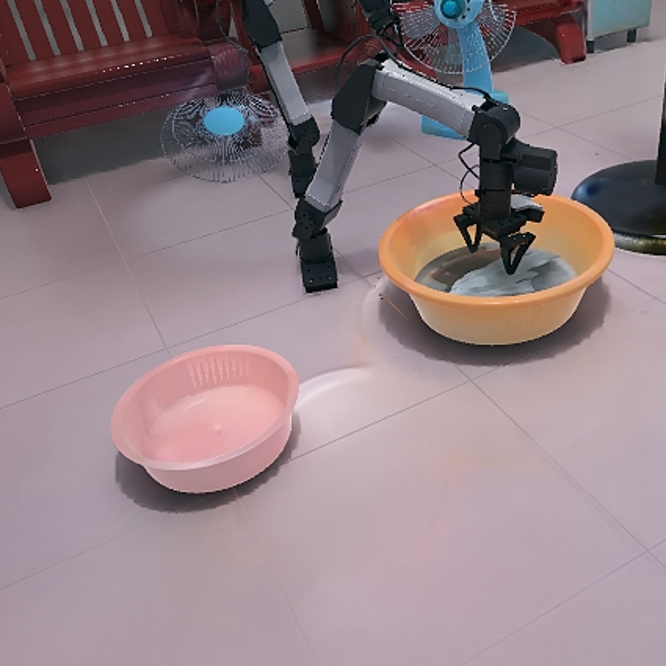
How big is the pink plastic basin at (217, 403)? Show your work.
Real size ≈ 25.6 cm
Opposite edges: (119, 449), (299, 389)
Size in the image = sqrt((299 - 119)^2 + (449 - 389)^2) = 190 px
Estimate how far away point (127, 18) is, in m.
2.240
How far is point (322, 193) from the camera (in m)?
1.373
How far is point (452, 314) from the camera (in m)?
1.206
